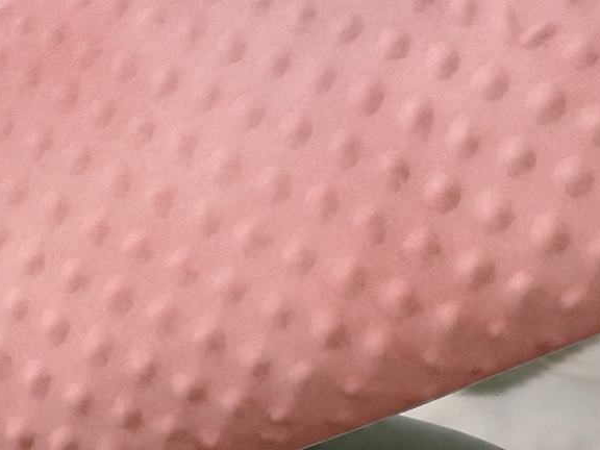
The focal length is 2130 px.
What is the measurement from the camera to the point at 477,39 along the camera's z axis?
0.76 meters

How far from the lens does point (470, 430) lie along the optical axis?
143.8 cm

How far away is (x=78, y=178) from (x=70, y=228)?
0.02 m

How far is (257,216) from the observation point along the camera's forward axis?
0.77 metres

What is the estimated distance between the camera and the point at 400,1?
775 mm

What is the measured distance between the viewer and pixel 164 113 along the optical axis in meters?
0.80

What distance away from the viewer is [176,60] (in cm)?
80.3

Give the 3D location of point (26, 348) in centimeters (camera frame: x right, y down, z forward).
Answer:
(-10.3, 4.7, 80.5)

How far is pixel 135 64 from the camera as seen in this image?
2.659ft

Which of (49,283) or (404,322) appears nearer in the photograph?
(404,322)

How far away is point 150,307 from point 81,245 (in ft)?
0.13

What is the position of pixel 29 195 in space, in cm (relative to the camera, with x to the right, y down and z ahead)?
(-10.4, -1.1, 81.8)

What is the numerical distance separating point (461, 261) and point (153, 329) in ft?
0.39

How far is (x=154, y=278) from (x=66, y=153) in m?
0.07

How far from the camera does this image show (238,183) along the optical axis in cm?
77.7

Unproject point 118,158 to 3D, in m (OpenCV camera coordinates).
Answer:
(-0.068, -0.025, 0.803)

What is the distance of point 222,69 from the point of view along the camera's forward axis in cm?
79.3

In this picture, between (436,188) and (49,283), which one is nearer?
(436,188)

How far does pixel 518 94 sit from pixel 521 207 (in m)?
0.04

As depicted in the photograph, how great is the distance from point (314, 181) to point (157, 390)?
0.10 metres
